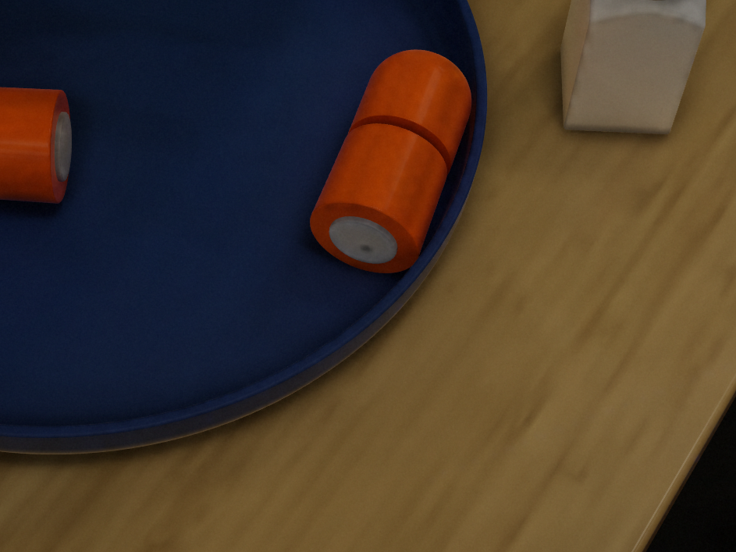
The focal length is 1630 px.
Report the depth value at the spot at (x=446, y=119).
[A] 474 millimeters
[B] 1014 millimeters
Answer: A
Report the depth value at the spot at (x=475, y=322).
[A] 472 millimeters
[B] 893 millimeters
Answer: A
Report the depth value at the spot at (x=610, y=526).
[A] 847 millimeters
[B] 438 millimeters
Answer: B
Report the depth value at the spot at (x=234, y=10).
[A] 244 millimeters
[B] 531 millimeters
[C] 360 millimeters
[D] 165 millimeters
Answer: B
Report the depth value at the spot at (x=466, y=264).
[A] 833 millimeters
[B] 483 millimeters
[C] 1435 millimeters
Answer: B
Report the depth value at the spot at (x=321, y=377).
[A] 741 millimeters
[B] 461 millimeters
Answer: B
Camera distance of the spot at (x=269, y=135)?
[A] 503 millimeters
[B] 123 millimeters
[C] 1017 millimeters
[D] 249 millimeters
Answer: A
How far is the spot at (x=475, y=322) to the spot at (x=446, y=119)?
[A] 60 millimeters
[B] 121 millimeters
Answer: A
